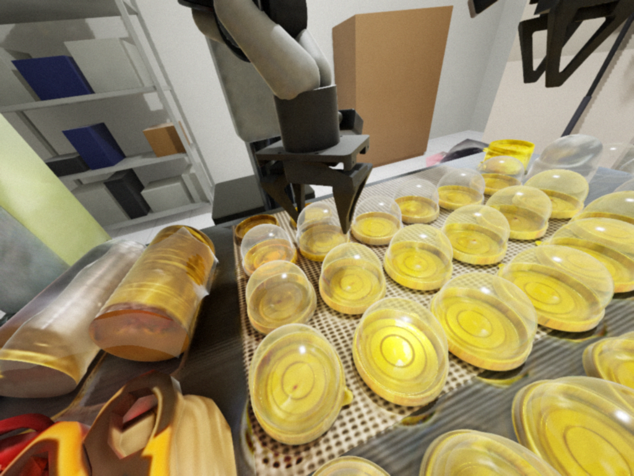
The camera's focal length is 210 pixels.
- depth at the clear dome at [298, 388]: 11.9 cm
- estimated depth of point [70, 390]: 17.1 cm
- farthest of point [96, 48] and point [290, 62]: point [96, 48]
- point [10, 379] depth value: 14.9 cm
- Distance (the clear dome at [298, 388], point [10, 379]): 20.9 cm
